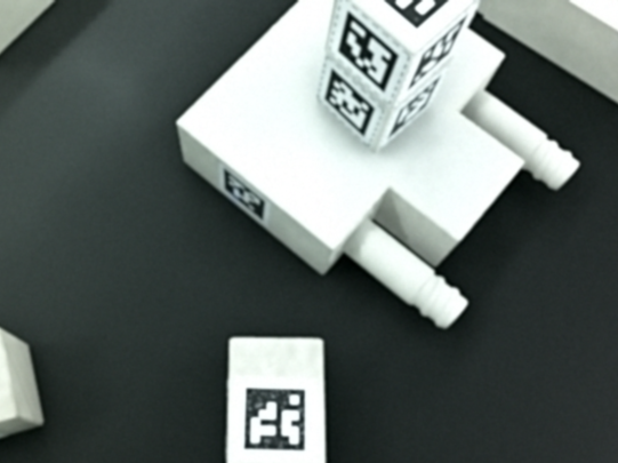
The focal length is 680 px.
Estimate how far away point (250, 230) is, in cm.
26.3
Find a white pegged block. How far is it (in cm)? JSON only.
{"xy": [267, 132], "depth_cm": 23.9}
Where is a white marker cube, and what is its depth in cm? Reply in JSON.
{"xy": [366, 110], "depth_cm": 21.9}
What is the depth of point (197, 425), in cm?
24.2
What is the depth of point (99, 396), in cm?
24.4
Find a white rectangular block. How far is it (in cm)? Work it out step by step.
Pixel: (261, 370)
Edges: (227, 443), (324, 443)
Size in the image = 324 − 227 = 97 px
True size ≈ 3.0 cm
Depth = focal length × true size ÷ size in the image = 680 × 3.0 ÷ 97 = 21.0 cm
